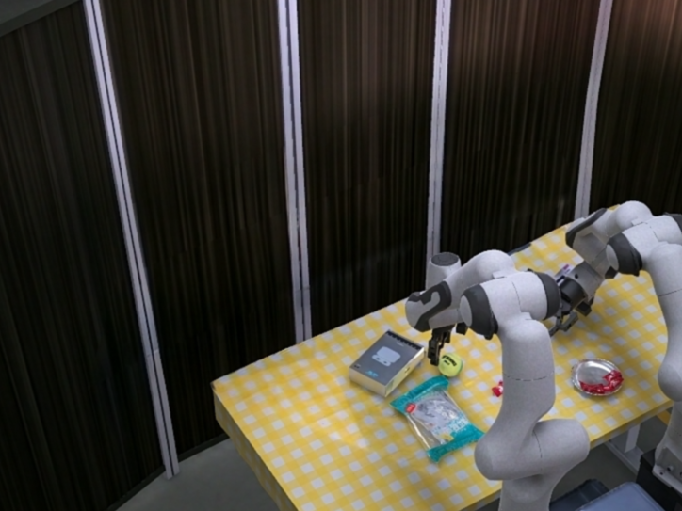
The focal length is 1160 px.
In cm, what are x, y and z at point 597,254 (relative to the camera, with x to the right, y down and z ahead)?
(70.0, -0.3, 316.4)

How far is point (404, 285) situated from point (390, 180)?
47.8 centimetres

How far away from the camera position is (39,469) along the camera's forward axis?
3316 millimetres

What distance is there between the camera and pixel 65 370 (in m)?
3.219

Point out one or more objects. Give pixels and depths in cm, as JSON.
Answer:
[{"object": "grey box", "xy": [394, 359], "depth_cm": 316.0}, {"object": "metal plate", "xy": [587, 371], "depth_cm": 317.9}]

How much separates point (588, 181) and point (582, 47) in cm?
52.0

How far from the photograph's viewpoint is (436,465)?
2940 millimetres

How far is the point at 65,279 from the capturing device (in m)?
3.062

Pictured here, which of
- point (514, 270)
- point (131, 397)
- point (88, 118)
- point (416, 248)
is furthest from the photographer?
point (416, 248)

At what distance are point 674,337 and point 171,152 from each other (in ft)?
4.512

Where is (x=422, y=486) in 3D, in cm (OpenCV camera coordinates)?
(20.3, 57.5, 289.1)

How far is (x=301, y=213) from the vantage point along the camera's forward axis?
11.477ft

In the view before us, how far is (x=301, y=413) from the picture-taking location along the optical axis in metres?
3.079

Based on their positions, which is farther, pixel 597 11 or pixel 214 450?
pixel 214 450

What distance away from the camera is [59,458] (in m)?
3.370

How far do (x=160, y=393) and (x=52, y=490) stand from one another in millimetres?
431

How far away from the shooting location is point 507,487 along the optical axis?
2.587 metres

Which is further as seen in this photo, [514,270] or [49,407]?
[49,407]
